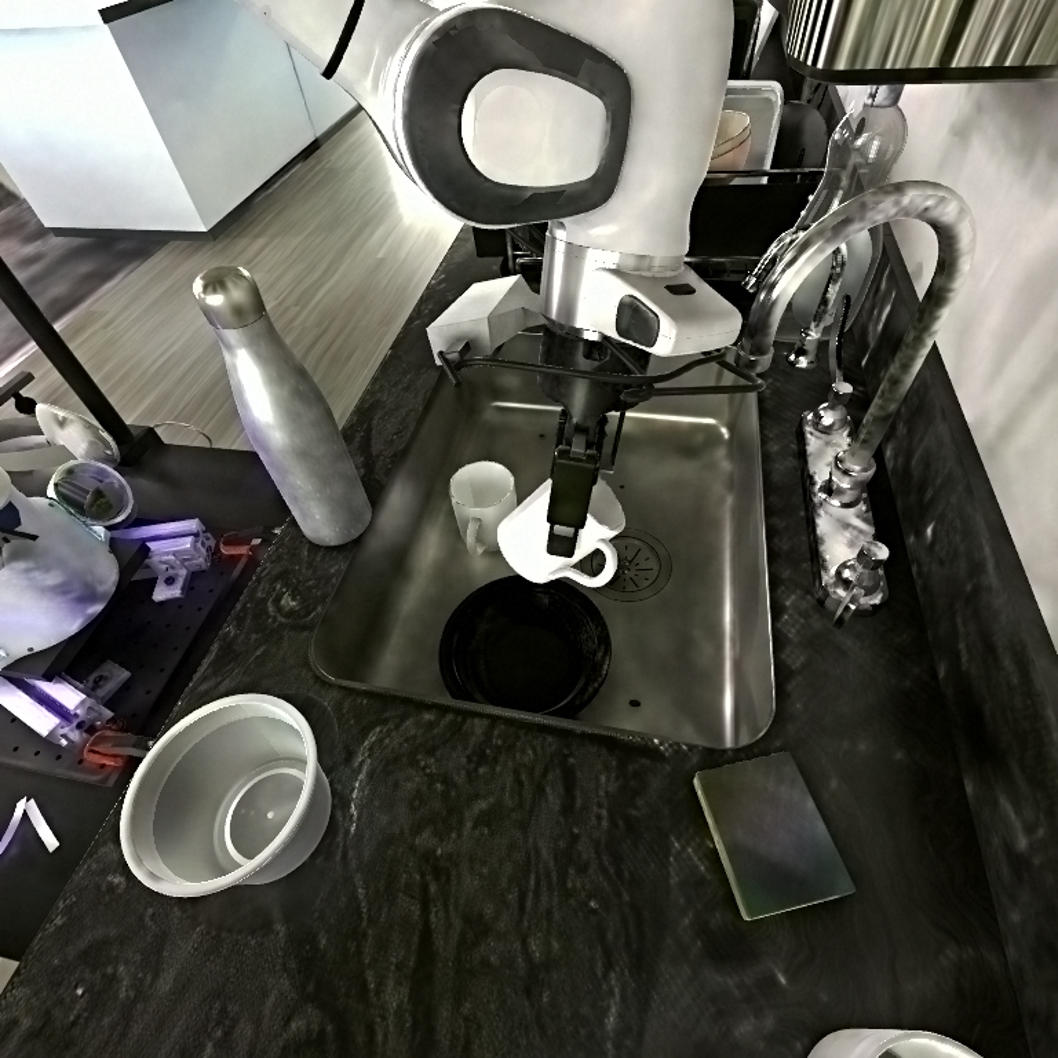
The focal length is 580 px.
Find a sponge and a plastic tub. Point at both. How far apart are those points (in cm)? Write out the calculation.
Sponge: at (739, 809), depth: about 38.4 cm
Plastic tub: at (250, 750), depth: about 43.0 cm
Offset in the image plane: about 34.5 cm
Depth offset = 43.0 - 38.4 = 4.6 cm
Total distance = sqrt(offset in the image plane^2 + depth offset^2) = sqrt(34.5^2 + 4.6^2) = 34.8 cm
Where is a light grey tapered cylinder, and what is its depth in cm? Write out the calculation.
Pixel: (302, 470)
Edges: (253, 446), (330, 408)
Span in the image = sqrt((330 - 253)^2 + (446 - 408)^2) = 86 px
Real span: about 6.9 cm
Depth = focal length * real span / span in the image = 580 * 6.9 / 86 = 46.5 cm
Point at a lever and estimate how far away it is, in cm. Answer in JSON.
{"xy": [842, 394], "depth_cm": 57.1}
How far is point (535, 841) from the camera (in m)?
0.40
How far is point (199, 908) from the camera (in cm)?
38.6
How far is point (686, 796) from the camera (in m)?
0.41
